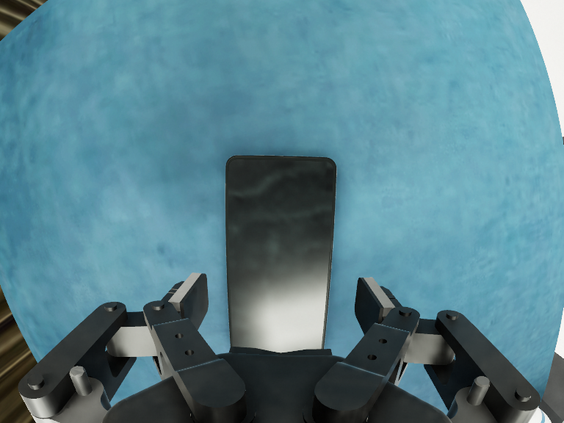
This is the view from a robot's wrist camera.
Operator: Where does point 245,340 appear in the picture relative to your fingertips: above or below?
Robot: Below.
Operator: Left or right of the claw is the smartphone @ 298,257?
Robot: Right.
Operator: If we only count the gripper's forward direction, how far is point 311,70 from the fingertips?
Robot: Around 5.4 cm.
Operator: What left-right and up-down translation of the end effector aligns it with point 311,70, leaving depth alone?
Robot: Right by 1.9 cm and up by 13.0 cm.
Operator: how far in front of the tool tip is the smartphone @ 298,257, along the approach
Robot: Around 4.5 cm.
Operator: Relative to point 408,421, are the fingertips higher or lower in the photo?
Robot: Higher.
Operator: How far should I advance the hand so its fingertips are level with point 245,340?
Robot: Around 4.4 cm.
